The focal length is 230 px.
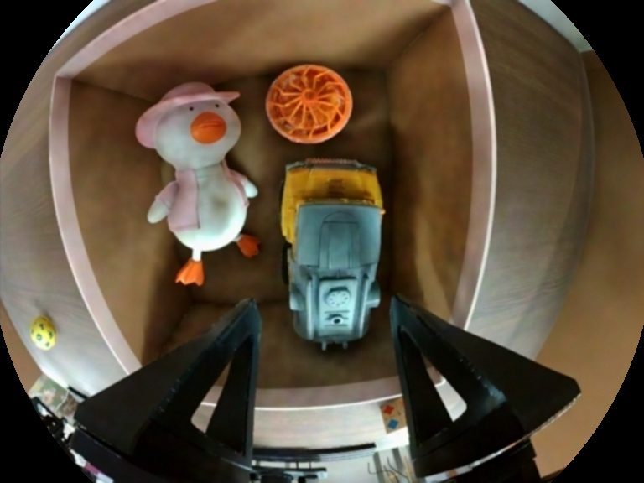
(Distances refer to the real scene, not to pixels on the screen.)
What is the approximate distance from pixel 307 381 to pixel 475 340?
3.66 inches

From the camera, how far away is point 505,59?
0.123 m

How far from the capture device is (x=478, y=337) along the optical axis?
4.9cm

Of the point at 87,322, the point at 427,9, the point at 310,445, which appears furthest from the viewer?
the point at 310,445

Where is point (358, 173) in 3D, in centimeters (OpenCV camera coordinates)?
(2.0, -3.8, 12.2)

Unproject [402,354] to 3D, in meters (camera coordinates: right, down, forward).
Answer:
(0.032, 0.045, 0.080)

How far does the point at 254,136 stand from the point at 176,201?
0.070m

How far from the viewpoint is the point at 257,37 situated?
3.10 inches

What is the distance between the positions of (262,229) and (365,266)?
0.297ft

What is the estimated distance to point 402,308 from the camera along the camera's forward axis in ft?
0.267

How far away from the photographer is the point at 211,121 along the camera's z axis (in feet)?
0.309

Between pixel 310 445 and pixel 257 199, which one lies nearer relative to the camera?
pixel 257 199

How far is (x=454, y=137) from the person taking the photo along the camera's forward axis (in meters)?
0.078

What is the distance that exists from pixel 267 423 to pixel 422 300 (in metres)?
0.316

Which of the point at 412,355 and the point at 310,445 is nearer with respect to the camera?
the point at 412,355

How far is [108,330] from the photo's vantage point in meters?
0.080

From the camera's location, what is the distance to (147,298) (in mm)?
121

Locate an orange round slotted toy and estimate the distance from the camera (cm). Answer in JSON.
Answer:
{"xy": [304, 119], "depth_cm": 12.2}
